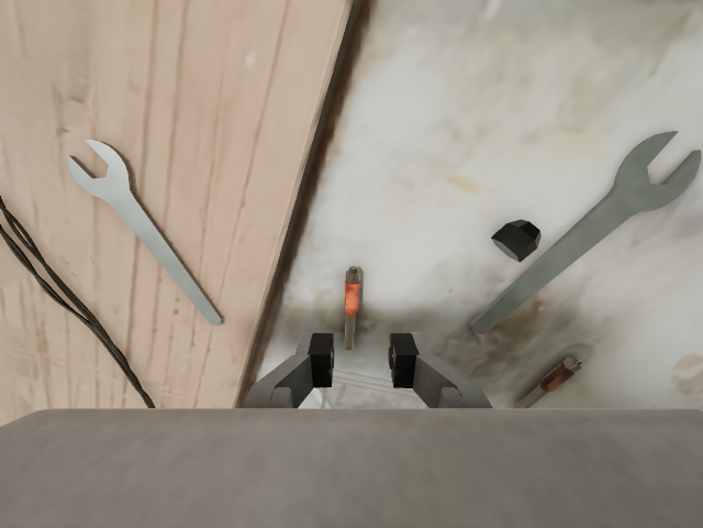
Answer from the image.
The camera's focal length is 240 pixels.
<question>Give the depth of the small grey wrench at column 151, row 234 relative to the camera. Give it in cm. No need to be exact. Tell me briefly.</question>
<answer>I'd estimate 12 cm.</answer>
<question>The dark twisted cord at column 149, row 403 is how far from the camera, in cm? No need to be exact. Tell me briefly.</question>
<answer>The dark twisted cord at column 149, row 403 sits about 16 cm away.</answer>
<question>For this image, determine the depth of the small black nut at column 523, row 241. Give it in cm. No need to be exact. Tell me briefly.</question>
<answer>The camera is 13 cm from the small black nut at column 523, row 241.</answer>
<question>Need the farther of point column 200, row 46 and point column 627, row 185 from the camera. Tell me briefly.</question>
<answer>I think point column 627, row 185.</answer>
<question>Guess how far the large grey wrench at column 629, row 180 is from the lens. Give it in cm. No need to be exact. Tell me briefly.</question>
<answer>Around 13 cm.</answer>
